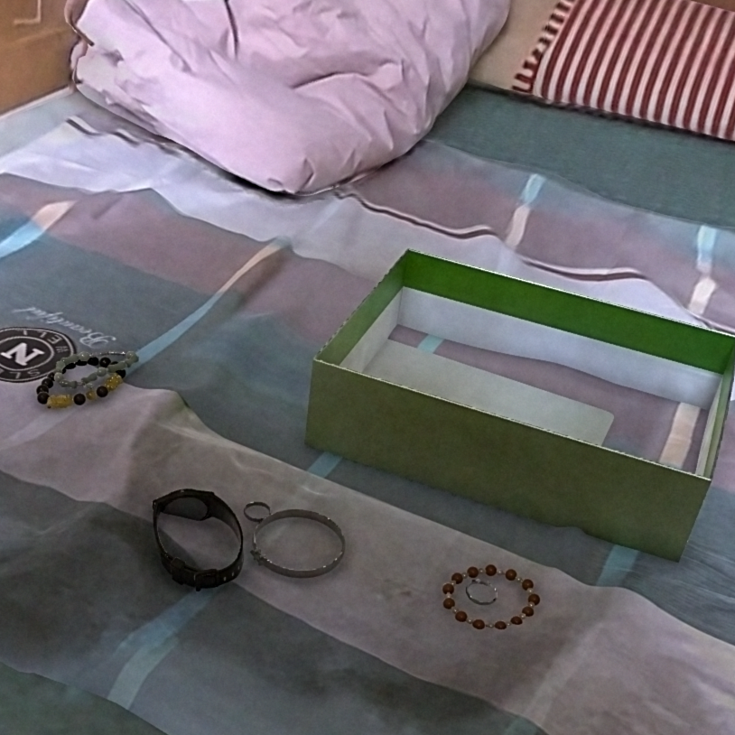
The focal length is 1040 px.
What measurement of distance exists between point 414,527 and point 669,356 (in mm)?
279

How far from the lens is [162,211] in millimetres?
1021

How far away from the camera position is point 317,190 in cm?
111.9

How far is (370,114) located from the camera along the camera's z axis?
3.852 ft

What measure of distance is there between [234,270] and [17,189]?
26.5 centimetres

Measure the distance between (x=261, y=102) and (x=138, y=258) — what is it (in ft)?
0.819

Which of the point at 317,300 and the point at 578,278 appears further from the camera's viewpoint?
the point at 578,278

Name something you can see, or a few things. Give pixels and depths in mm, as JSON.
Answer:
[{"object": "pink bedding", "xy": [285, 73], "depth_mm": 1168}, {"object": "open green box", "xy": [402, 403], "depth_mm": 707}, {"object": "brown bead bracelet", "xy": [461, 616], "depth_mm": 618}, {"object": "black band watch", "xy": [205, 505], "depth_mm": 658}, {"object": "silver bangle", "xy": [309, 574], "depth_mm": 637}]

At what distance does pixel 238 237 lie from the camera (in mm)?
1027

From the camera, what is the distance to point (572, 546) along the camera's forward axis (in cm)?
69.0

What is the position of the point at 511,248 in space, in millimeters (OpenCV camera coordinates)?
(143, -118, 1063)

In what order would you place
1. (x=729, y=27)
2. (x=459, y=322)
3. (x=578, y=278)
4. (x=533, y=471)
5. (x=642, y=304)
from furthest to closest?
(x=729, y=27) > (x=578, y=278) > (x=642, y=304) > (x=459, y=322) > (x=533, y=471)

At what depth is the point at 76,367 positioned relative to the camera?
79.8cm

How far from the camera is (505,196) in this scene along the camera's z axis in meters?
1.164

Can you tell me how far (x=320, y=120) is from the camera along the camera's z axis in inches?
44.55

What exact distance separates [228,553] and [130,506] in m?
0.070

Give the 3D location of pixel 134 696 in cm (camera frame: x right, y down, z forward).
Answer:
(-12.6, 17.9, 55.1)

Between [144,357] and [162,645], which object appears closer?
[162,645]
